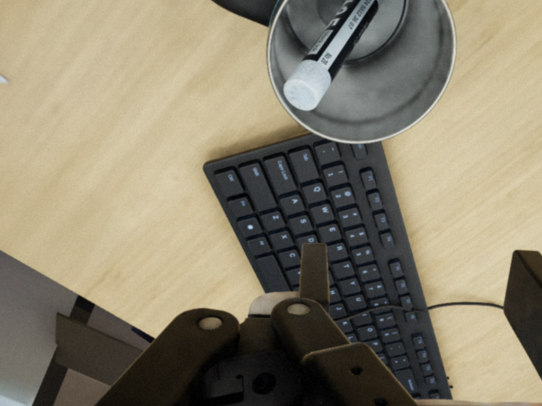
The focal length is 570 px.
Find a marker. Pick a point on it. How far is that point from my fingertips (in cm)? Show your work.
Where the fingertips would meet: at (414, 270), depth ≈ 17.3 cm
Marker: at (358, 19), depth ≈ 29.5 cm
Ahead = object depth - fingertip depth = 29.5 - 17.3 = 12.2 cm
Right of the fingertips ≈ -1.0 cm
Down from the fingertips ≈ -12.2 cm
Straight-line distance = √(ahead² + right² + down²) = √(12.2² + (-1.0)² + (-12.2)²) = 17.3 cm
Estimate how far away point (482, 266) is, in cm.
49.2
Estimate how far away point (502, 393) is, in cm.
59.7
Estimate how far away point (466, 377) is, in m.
0.578
